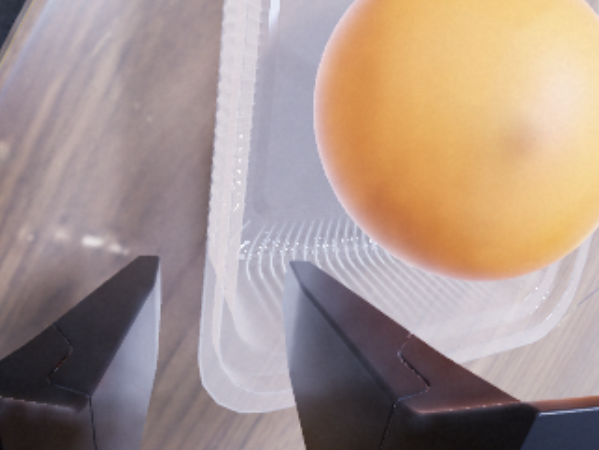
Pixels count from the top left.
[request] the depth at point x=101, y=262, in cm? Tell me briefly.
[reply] Point x=101, y=262 sits 14.3 centimeters from the camera.
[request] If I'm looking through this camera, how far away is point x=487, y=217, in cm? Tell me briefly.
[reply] The range from the camera to point x=487, y=217 is 10.5 centimeters.
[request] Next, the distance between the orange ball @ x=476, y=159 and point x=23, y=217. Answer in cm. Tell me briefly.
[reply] The orange ball @ x=476, y=159 and point x=23, y=217 sit about 10.0 centimeters from each other.
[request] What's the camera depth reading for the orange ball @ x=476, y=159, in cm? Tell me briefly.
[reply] Looking through the camera, the orange ball @ x=476, y=159 is about 10.0 centimeters away.
